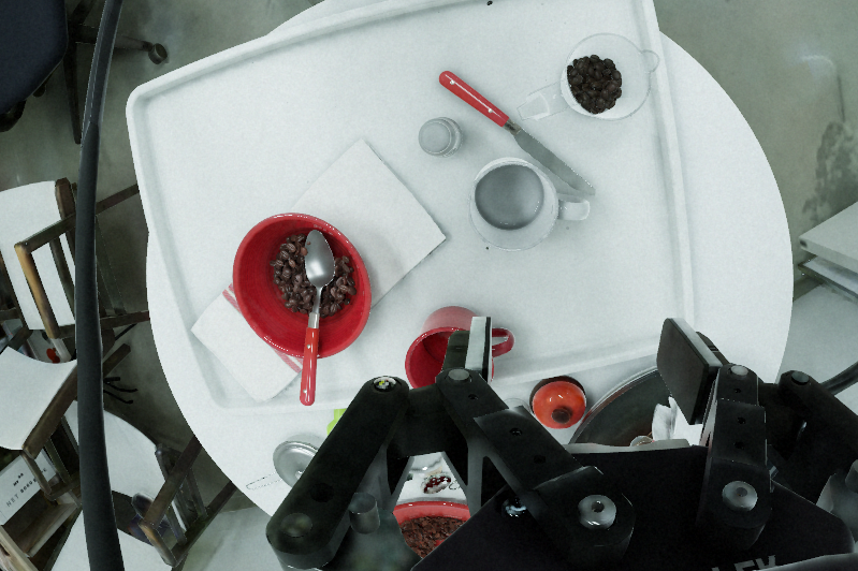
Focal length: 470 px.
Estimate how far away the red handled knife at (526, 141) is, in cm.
50.6
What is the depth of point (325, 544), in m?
0.061
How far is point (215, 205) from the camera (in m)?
0.498
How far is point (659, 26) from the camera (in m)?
1.152
